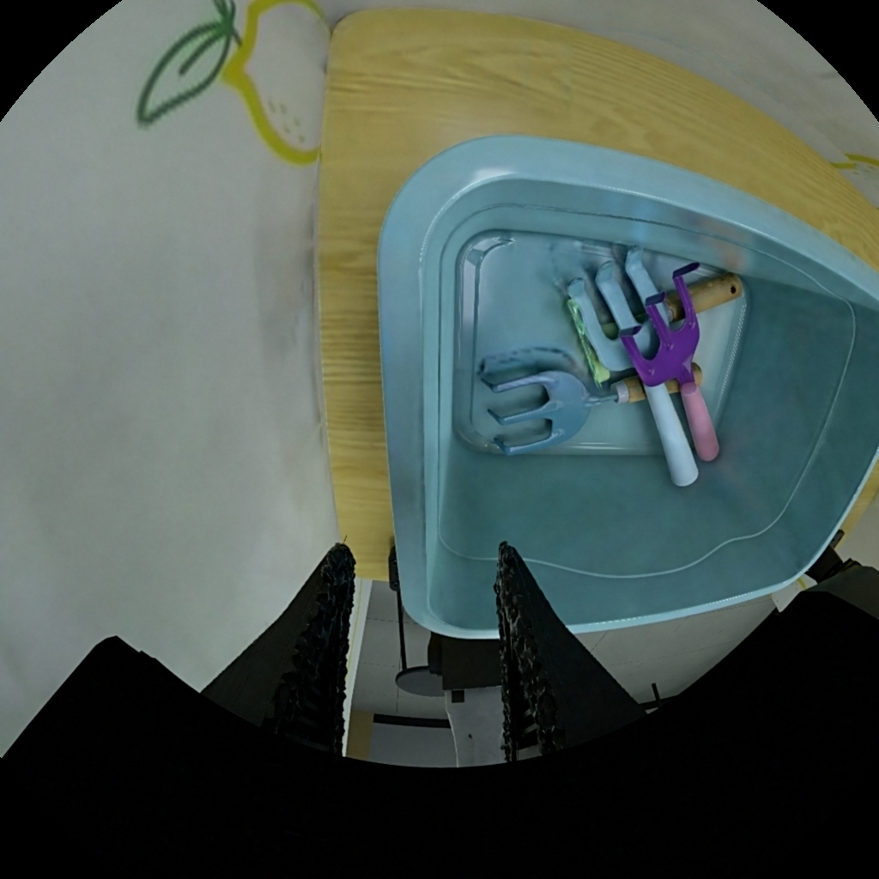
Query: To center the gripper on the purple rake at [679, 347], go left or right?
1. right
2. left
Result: 1. right
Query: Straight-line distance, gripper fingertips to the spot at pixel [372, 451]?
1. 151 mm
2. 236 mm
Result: 2. 236 mm
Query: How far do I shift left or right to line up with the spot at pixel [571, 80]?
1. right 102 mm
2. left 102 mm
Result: 1. right 102 mm
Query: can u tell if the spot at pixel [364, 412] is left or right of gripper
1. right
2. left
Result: 2. left
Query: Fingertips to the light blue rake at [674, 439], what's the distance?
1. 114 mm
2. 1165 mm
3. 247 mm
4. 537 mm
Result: 3. 247 mm
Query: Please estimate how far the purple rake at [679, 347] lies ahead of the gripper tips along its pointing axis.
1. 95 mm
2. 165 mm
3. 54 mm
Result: 2. 165 mm
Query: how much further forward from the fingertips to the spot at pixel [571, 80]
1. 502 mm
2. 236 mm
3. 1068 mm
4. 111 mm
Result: 2. 236 mm
